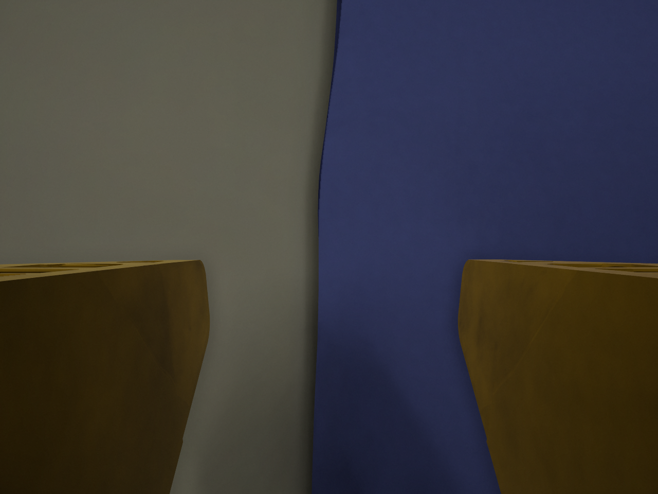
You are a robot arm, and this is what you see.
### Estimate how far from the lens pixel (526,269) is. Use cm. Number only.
6.6

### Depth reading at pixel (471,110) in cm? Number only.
13.2

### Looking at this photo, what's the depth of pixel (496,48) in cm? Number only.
13.7

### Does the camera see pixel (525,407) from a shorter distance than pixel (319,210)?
yes

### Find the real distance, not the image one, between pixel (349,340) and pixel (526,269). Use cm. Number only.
5.8

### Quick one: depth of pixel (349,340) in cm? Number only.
11.8

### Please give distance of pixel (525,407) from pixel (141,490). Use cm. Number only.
4.9

